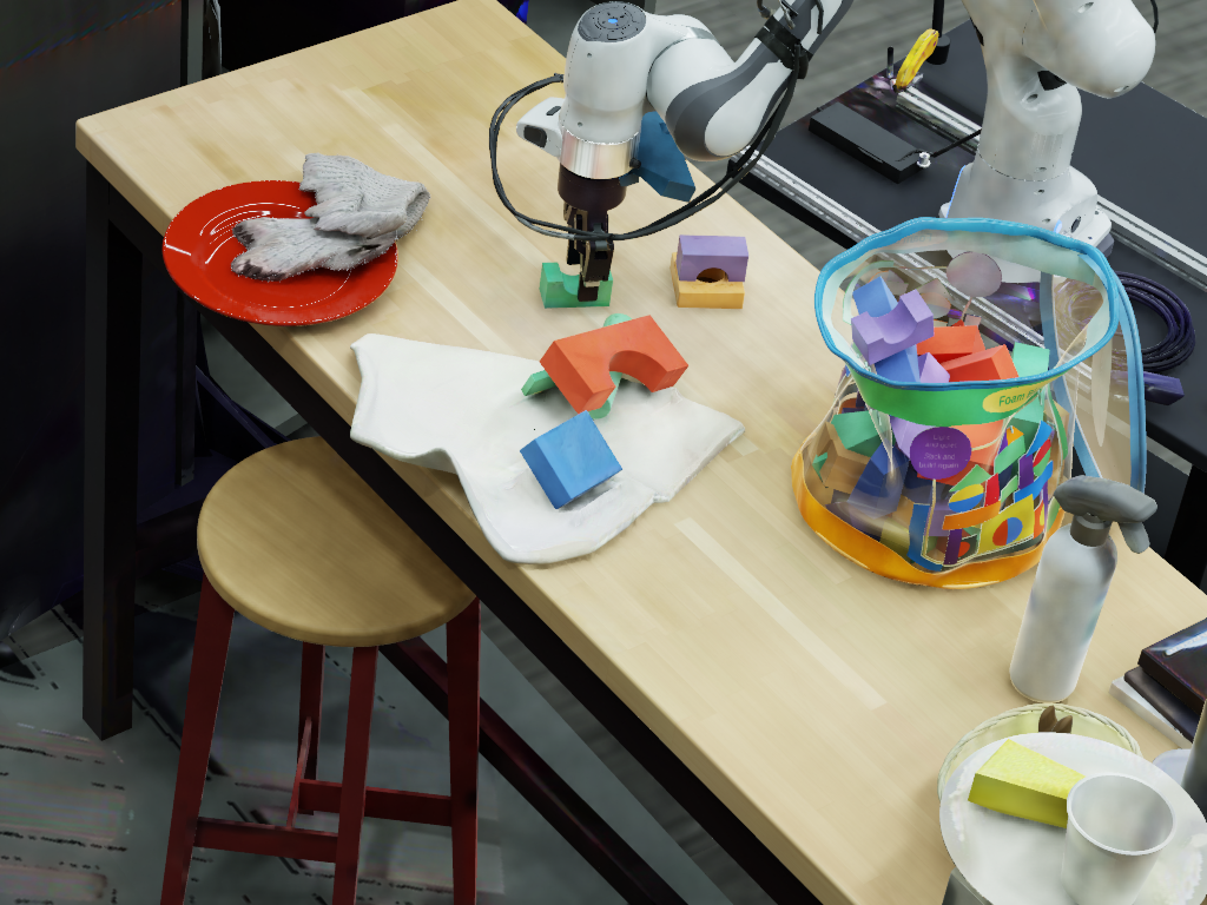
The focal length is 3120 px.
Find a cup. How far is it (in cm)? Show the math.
Position in the image: (1125, 834)
Edges: (1065, 836), (1168, 844)
Apparent size = sqrt((1168 - 1065)^2 + (844 - 836)^2) = 103 px
Actual size: about 8.7 cm
Depth = focal length * actual size / apparent size = 3120 * 8.7 / 103 = 263.5 cm
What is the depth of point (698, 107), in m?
3.21
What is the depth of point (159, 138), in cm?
361.4
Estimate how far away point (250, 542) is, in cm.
357.8
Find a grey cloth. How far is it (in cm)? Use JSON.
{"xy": [345, 195], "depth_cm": 348.5}
